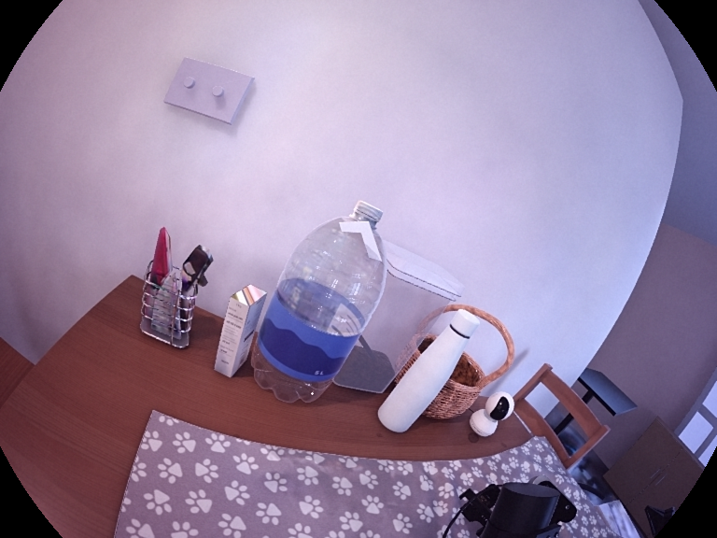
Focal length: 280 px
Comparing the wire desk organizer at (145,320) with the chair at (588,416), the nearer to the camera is the wire desk organizer.
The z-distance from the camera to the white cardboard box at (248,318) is 37 centimeters.
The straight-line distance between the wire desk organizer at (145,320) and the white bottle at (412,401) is 48 centimeters.
